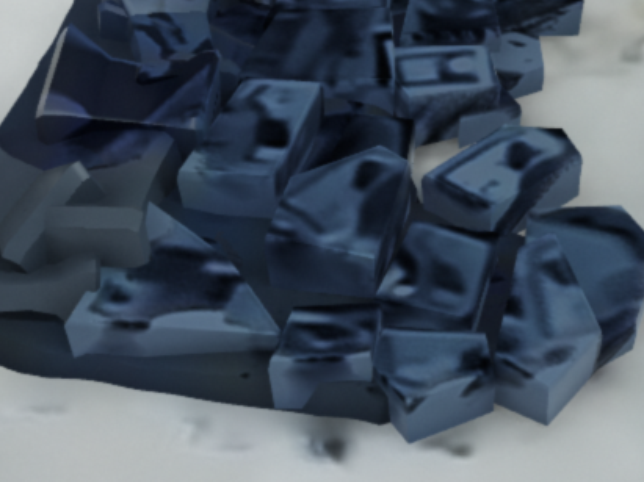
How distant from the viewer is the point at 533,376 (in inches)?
25.43

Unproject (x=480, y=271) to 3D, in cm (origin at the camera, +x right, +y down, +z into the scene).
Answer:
(4.1, 0.8, 67.4)

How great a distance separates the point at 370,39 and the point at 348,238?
0.072 meters

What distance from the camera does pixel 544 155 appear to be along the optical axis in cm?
69.8

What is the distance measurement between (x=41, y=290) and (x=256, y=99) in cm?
8.0

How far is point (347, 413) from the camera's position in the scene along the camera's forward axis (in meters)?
0.658

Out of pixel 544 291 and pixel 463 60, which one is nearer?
pixel 544 291

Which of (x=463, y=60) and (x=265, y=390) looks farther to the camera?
(x=463, y=60)

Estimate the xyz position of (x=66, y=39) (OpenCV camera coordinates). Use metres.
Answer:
(-0.067, -0.053, 0.684)

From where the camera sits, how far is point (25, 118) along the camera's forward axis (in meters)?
0.691

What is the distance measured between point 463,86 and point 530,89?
0.034 m

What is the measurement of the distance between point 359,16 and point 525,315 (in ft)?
0.349

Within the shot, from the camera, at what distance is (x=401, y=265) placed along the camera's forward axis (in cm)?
66.9

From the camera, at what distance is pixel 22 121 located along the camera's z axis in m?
0.690

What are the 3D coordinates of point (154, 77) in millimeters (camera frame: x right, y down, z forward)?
(-44, -43, 682)

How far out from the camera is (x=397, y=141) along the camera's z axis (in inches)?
27.45

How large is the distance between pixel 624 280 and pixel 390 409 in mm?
74

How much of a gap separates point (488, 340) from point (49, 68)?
14.1 centimetres

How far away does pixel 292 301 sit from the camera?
67.2 centimetres

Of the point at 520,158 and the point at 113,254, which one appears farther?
the point at 520,158

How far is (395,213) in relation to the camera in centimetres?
67.5
